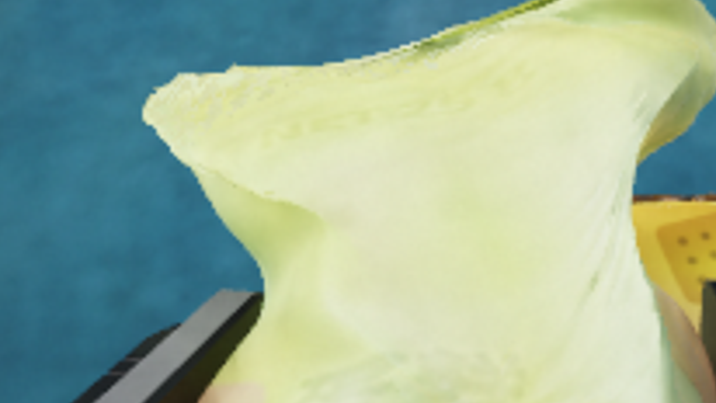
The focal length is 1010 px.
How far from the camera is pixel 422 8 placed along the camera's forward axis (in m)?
0.286

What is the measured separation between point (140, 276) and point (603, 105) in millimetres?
157

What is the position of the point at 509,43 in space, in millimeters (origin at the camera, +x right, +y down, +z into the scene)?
(21, -21, 135)

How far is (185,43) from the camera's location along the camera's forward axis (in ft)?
0.947

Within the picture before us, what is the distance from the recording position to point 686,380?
0.121m

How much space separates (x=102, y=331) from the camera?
24.6cm

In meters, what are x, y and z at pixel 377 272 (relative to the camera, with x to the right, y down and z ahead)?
(0.002, 0.008, 0.112)

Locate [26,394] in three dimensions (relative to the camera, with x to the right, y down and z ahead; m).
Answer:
(-0.072, 0.042, 0.241)

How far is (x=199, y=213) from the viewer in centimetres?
26.0

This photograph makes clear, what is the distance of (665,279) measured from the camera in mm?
188

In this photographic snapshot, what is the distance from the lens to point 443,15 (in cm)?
28.3

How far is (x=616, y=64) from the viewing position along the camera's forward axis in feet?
0.404

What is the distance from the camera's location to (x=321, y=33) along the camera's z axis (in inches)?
11.23
